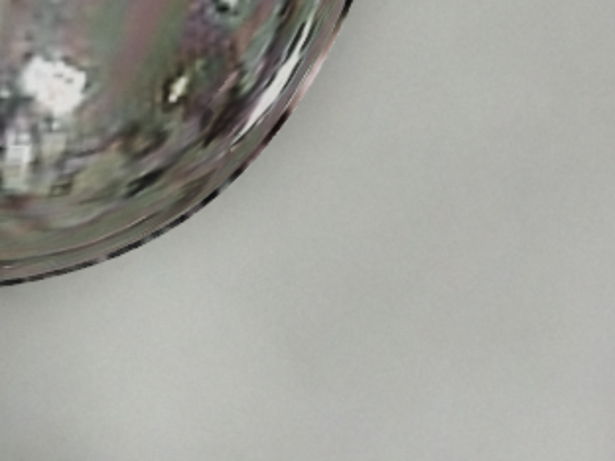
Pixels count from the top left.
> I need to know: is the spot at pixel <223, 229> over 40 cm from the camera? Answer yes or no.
No
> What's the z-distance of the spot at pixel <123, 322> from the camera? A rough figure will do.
It's about 23 cm away.
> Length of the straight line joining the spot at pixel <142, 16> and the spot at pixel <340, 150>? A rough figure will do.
Around 3 cm.
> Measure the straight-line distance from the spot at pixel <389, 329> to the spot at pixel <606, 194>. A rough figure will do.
Roughly 4 cm.
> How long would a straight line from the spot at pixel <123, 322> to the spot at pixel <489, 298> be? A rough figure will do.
Roughly 5 cm.
